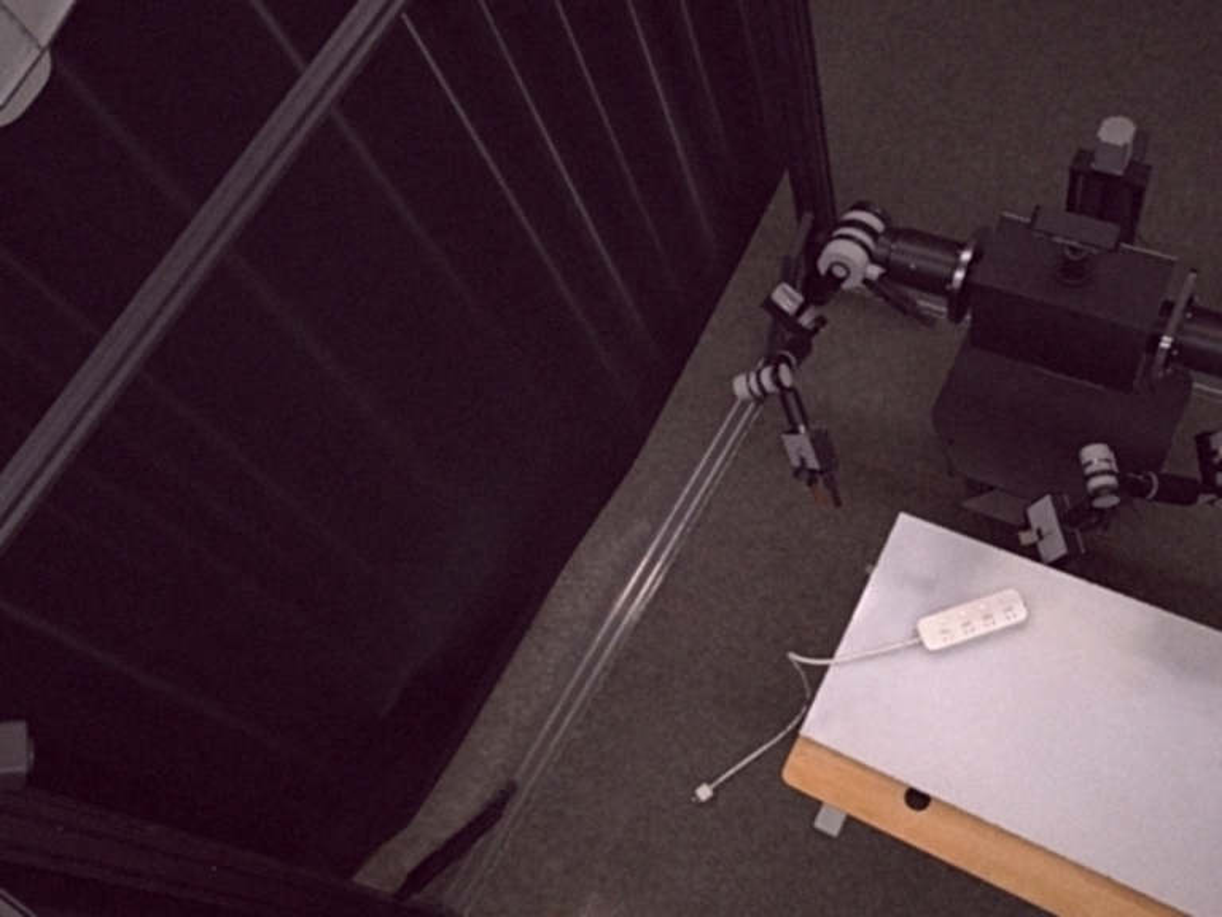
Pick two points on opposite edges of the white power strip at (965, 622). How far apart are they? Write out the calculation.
Actual size ≈ 23.2 cm
Endpoints: (913, 641), (1027, 602)
Apparent size = sqrt((1027 - 913)^2 + (641 - 602)^2) = 120 px
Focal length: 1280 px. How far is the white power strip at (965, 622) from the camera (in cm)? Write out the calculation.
Distance from the camera = focal length * actual size / apparent size = 1280 * 23.2 / 120 = 247.5 cm
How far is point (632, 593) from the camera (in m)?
3.357
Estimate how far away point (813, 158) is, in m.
3.110
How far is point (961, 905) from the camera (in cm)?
288.0
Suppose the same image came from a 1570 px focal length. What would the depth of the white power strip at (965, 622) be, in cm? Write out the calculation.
Distance from the camera = focal length * actual size / apparent size = 1570 * 23.2 / 120 = 303.5 cm
